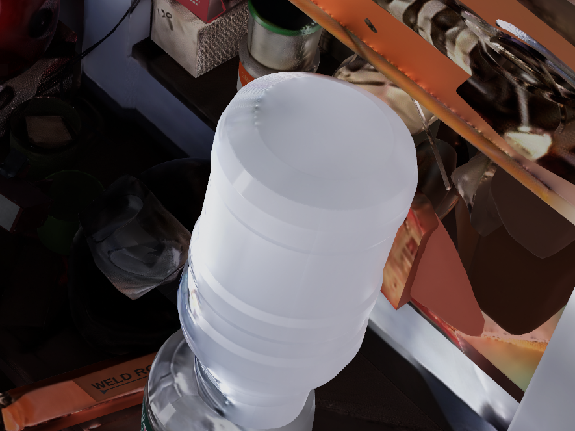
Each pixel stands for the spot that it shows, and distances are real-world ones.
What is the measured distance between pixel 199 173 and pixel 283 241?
569mm

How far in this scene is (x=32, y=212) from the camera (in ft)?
7.130

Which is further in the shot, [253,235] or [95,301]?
[95,301]

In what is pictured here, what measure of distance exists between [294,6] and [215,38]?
16.6 cm

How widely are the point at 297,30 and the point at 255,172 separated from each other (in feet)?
1.828

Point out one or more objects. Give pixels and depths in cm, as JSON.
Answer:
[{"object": "orange cardboard box", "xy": [71, 405], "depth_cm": 216.0}, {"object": "upturned water jar", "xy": [323, 195], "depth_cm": 164.7}, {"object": "white box", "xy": [168, 19], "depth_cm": 231.3}]

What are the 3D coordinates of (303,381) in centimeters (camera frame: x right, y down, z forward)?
(1.9, 19.8, 184.4)

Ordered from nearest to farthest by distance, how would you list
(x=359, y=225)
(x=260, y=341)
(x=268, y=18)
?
(x=359, y=225) < (x=260, y=341) < (x=268, y=18)

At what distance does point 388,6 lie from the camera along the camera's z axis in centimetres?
197.0

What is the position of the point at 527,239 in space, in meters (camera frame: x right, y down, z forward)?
(0.308, 0.031, 1.978)

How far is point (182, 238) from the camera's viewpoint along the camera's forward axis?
2.153m

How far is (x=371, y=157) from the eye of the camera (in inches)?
66.39

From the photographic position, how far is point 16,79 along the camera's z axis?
2.404 m

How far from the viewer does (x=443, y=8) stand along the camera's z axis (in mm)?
1927

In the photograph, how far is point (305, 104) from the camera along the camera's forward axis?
1.721m

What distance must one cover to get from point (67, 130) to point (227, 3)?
0.373m

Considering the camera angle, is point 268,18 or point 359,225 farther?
point 268,18

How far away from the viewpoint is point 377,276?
179.3 cm
